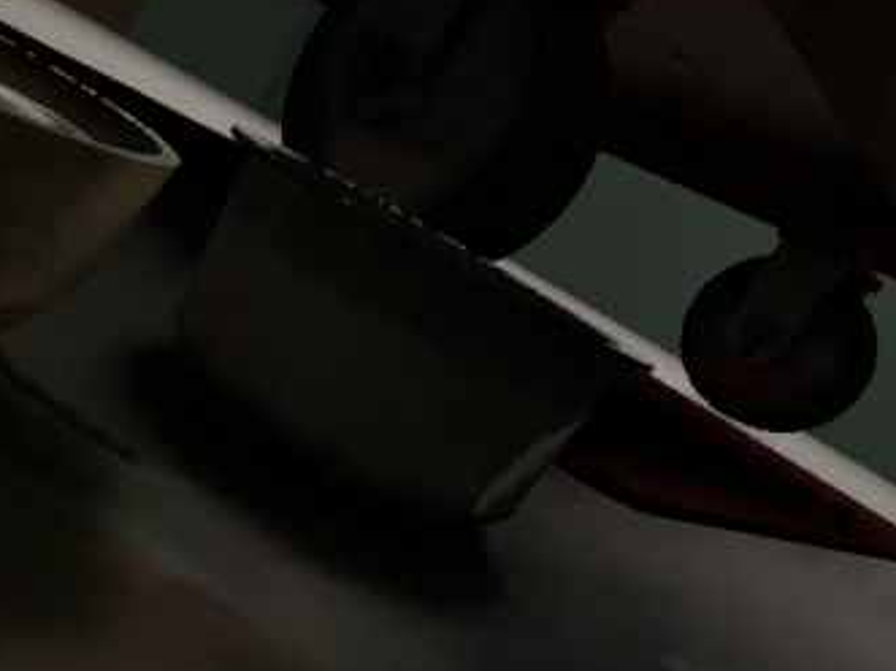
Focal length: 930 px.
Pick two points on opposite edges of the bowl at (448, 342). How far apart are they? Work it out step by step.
Actual size ≈ 7.2 cm
Opposite edges: (200, 259), (554, 461)
Size in the image = √((554 - 200)² + (461 - 259)²) = 408 px
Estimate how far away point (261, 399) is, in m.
0.15
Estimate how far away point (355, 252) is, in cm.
14.5
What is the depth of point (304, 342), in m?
0.15
